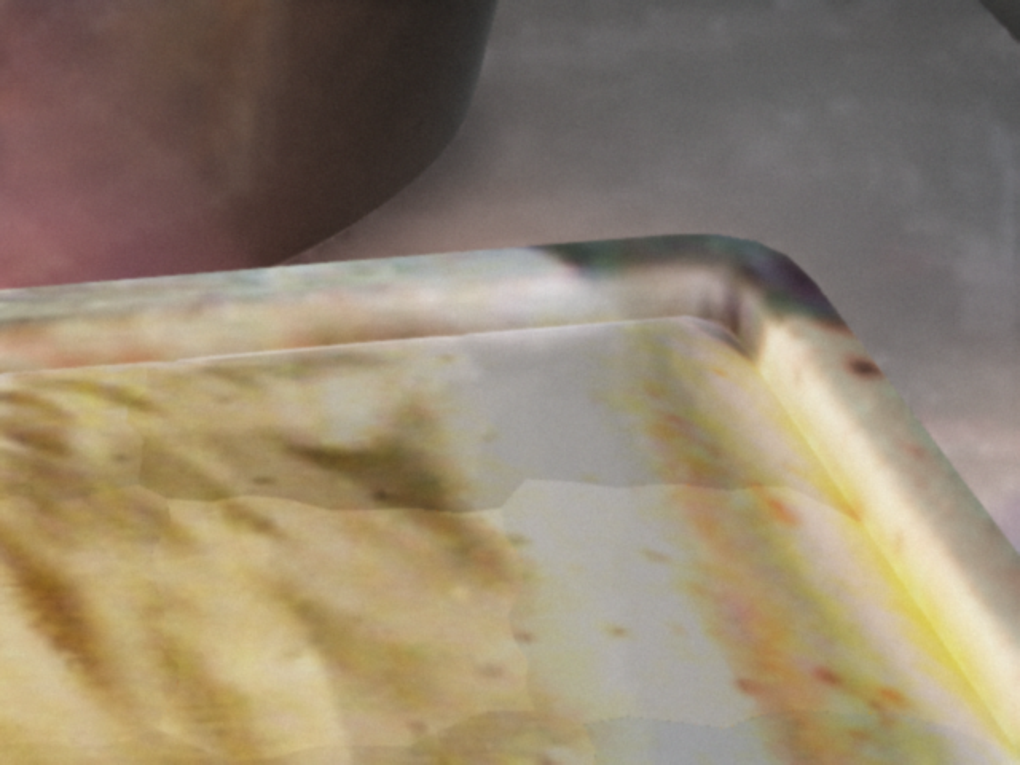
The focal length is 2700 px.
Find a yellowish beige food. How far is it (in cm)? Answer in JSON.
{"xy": [353, 445], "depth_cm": 37.9}
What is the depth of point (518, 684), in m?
0.34
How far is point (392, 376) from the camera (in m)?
0.40
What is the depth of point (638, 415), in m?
0.39
